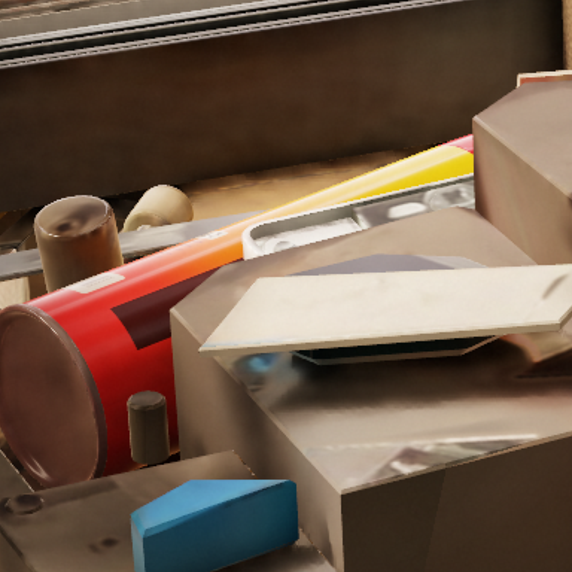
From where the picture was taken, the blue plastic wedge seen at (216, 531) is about 99.8 centimetres away.
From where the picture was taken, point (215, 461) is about 106.5 centimetres away.
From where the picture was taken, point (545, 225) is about 110.3 centimetres away.
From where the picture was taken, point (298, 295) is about 105.0 centimetres away.
